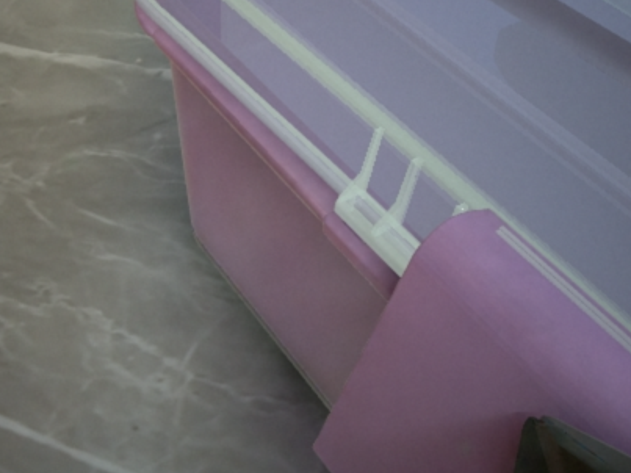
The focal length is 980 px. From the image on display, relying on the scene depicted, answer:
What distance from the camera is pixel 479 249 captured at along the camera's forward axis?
13.0 cm

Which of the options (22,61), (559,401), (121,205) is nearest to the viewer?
(559,401)

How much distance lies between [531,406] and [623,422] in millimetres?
11

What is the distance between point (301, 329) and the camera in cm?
20.9

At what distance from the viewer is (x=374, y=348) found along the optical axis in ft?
0.462

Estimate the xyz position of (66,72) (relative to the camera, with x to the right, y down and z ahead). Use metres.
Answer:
(-0.077, -0.051, 0.298)

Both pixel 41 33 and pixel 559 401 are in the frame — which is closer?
pixel 559 401

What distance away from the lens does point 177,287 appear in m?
0.240

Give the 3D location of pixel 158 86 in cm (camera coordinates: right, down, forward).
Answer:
(-4.8, -4.5, 29.5)

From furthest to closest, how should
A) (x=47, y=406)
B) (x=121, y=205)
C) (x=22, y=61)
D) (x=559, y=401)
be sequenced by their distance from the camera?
(x=22, y=61) > (x=121, y=205) > (x=47, y=406) > (x=559, y=401)

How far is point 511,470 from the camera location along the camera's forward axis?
125 millimetres

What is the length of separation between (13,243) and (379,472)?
13.9 centimetres

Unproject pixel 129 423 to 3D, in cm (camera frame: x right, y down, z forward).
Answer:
(-4.0, 4.1, 21.2)

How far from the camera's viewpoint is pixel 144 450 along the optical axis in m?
0.208

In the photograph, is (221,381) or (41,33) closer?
(221,381)

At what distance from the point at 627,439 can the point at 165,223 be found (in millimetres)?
161

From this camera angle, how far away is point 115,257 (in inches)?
9.66

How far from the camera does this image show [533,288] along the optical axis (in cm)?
12.5

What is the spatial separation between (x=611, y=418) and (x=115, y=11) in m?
0.251

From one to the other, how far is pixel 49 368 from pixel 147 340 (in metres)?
0.023

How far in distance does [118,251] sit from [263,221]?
0.060 m

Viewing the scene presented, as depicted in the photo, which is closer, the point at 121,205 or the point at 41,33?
the point at 121,205

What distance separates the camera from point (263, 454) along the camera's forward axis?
0.686 feet
